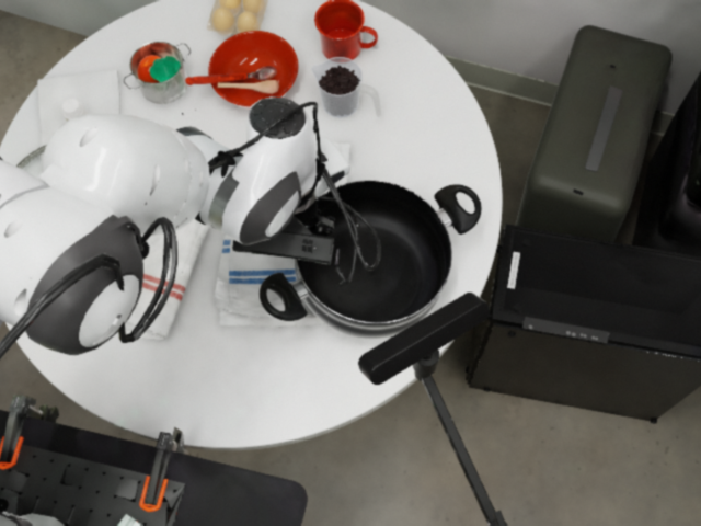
Would you say the green toy vegetable near <160, 69> or the surface at <209, 192> is farther from the camera? Use a full sentence.
Comparing how far the green toy vegetable near <160, 69> and the surface at <209, 192> are from the camera, the farther is the green toy vegetable near <160, 69>.
What depth does the camera see the red mug near <341, 34> at? Use a full sentence.
In camera coordinates, the red mug near <341, 34> has a depth of 5.4 feet.
I need to know: is the surface at <460, 12> nearer the camera than the measuring cup near <341, 105> is?
nope
quick q: the red handled spoon near <267, 70> under 10 feet from the cam?
yep
Looking at this photo, what's the depth of the surface at <406, 228>? Use a full sentence.
From where the picture was taken, the surface at <406, 228> is about 4.8 feet away.
From the camera, how far is the surface at <279, 16>? Use a full sentence.
In this image, the depth of the surface at <279, 16> is roughly 5.5 feet.
What is the distance between the red handled spoon near <267, 70> and the surface at <421, 153>, measured point to point? Use a full sentence.
The surface at <421, 153> lies at a distance from the red handled spoon near <267, 70> of about 1.1 feet.
